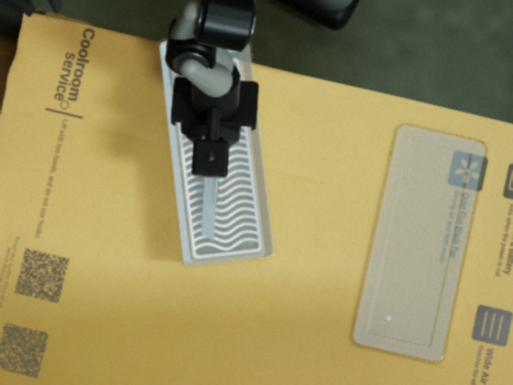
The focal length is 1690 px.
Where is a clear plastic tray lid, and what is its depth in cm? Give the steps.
Pixel: (422, 193)
Edges: (394, 355), (443, 132)
Size in the image = sqrt((443 - 394)**2 + (355 - 132)**2) = 228 px
Real size ~ 28.8 cm
Depth = focal length * real size / size in the image = 1690 * 28.8 / 228 = 213.5 cm
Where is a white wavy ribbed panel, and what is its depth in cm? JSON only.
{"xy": [191, 230], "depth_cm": 210.3}
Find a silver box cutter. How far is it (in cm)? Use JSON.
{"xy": [211, 204], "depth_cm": 208.9}
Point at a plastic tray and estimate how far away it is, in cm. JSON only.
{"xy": [266, 203], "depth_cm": 206.5}
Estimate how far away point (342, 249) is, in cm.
211.6
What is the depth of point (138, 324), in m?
2.094
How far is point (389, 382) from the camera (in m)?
2.095
